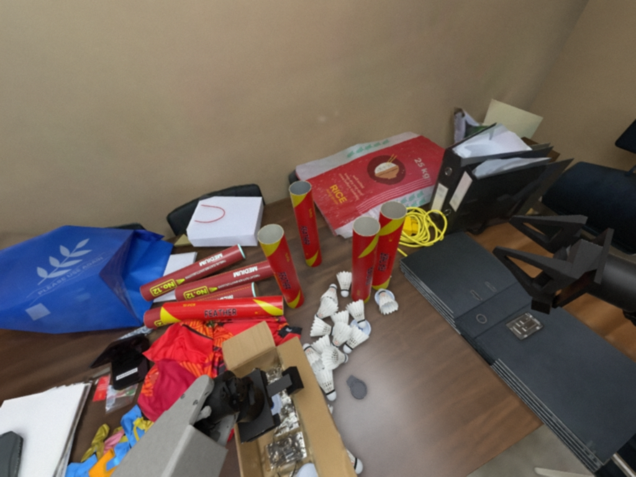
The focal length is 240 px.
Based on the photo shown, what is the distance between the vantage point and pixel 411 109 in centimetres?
143.2

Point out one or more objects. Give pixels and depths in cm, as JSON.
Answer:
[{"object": "white paper bag", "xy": [215, 226], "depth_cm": 95.0}, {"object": "shuttlecock", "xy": [359, 335], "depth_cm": 66.3}]

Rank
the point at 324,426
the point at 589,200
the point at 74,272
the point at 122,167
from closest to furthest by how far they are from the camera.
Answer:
the point at 324,426
the point at 74,272
the point at 122,167
the point at 589,200

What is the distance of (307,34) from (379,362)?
1.216m

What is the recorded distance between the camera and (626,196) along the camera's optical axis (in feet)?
4.193

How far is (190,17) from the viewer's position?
0.823 meters

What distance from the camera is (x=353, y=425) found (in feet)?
1.907

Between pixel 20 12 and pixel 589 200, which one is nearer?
pixel 20 12

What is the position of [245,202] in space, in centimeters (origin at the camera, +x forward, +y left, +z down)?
(102.4, 30.2, -14.9)

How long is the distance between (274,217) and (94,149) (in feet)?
2.464

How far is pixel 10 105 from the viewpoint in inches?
31.45

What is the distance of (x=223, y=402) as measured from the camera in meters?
0.348

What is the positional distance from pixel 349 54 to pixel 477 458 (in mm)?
1431

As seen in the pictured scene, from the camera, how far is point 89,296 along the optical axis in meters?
0.666

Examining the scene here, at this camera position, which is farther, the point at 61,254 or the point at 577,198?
the point at 577,198

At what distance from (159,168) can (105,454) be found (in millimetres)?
1009

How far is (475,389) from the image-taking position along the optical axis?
0.602 m

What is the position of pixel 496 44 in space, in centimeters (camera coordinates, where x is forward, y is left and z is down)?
(135.9, -99.1, -107.7)
